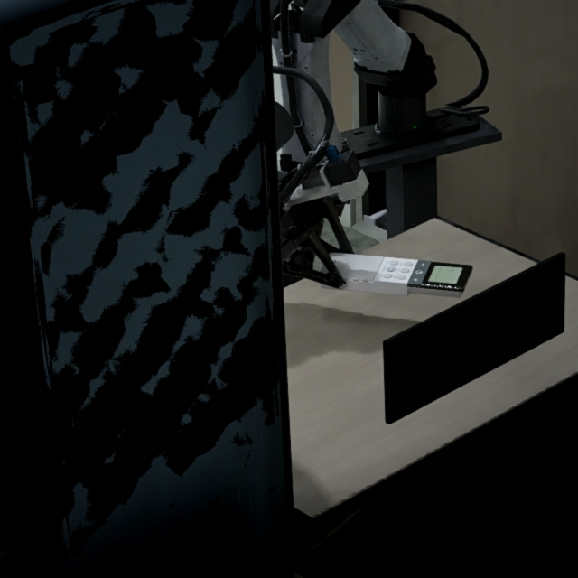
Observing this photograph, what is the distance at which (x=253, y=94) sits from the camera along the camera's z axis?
6.702 feet

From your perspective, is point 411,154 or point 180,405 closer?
point 180,405

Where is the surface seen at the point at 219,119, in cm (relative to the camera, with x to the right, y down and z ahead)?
(-6.3, -15.4, 205.1)

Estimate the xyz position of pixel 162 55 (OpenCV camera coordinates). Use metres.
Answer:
(-0.106, -0.196, 1.895)

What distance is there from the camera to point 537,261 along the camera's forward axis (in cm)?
336.6

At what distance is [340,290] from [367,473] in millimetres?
389

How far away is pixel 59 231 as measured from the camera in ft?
6.455

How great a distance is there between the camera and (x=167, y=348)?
2.017 metres

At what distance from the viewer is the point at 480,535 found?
7.991 feet

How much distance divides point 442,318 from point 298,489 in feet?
0.737

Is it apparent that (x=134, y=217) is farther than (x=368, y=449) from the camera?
No

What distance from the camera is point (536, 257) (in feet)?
11.043

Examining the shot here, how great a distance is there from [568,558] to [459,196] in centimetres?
99.3

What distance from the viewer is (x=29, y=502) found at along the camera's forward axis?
198.7cm

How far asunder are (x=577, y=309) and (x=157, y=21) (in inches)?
31.35

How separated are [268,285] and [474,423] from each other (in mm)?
352

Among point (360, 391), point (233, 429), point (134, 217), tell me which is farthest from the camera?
point (360, 391)

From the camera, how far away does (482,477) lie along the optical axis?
94.58 inches

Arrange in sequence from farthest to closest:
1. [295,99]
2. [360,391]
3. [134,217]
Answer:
[295,99]
[360,391]
[134,217]

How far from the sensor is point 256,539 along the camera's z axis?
7.486 ft

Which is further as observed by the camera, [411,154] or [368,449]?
[411,154]

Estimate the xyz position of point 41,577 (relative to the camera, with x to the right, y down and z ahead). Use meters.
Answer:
(-0.221, 0.258, 2.024)

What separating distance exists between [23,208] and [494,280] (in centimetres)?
91.5
